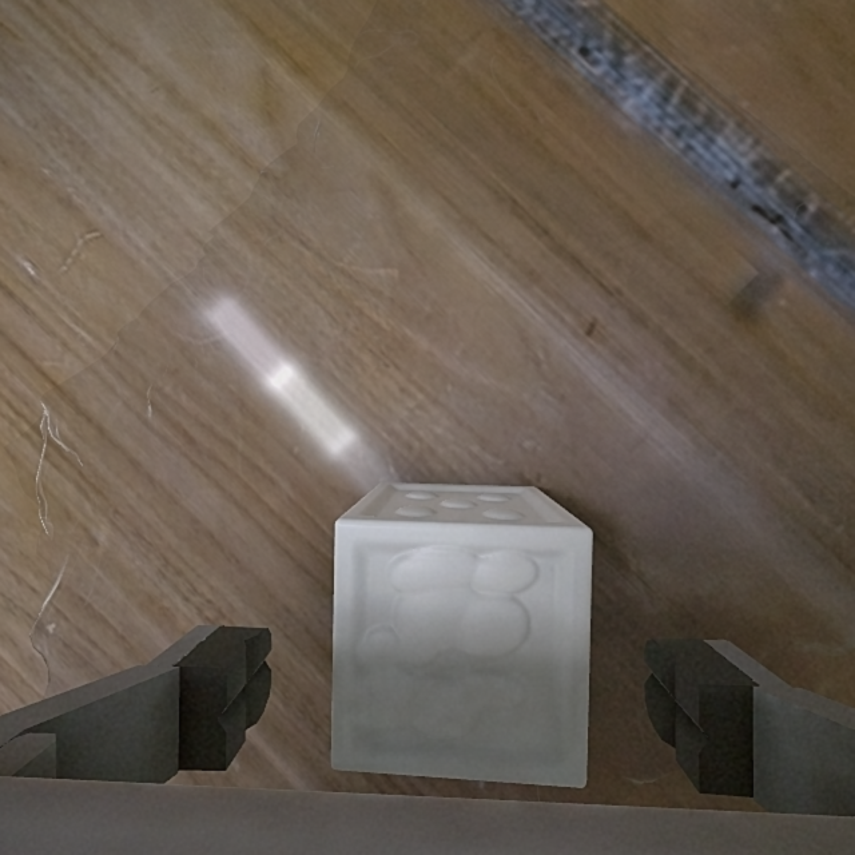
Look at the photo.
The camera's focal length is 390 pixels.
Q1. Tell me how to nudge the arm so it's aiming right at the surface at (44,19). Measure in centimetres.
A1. 14.8cm to the left / 20.1cm up

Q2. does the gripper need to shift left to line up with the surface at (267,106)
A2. yes

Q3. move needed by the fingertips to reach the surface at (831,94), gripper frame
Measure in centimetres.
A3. 12.4cm to the right / 16.0cm up / 4.8cm forward

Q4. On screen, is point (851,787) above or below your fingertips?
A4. below

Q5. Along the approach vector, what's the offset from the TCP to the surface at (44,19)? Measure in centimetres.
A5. 5.1cm

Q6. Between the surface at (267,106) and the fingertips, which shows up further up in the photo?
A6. the surface at (267,106)

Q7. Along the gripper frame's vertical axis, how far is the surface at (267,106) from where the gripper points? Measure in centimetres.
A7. 16.5cm up

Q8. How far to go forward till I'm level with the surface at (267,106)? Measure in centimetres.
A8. 5.1cm

